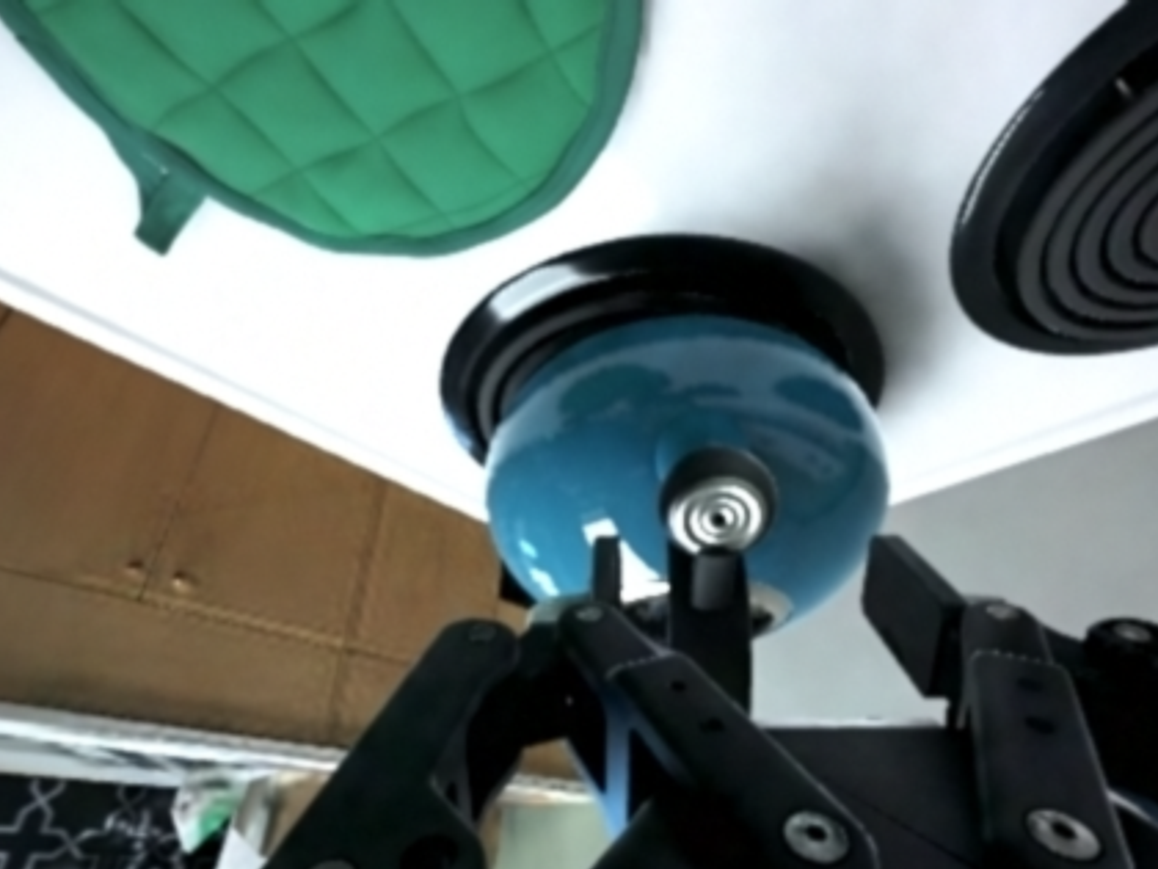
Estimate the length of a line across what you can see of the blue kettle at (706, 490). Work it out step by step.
True span ≈ 17.1 cm
Opposite edges: (521, 388), (856, 573)
Span in pixels = √((856 − 521)² + (573 − 388)²) = 383 px
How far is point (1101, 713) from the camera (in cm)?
10.9
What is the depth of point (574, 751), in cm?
11.4
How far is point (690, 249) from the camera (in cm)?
27.2
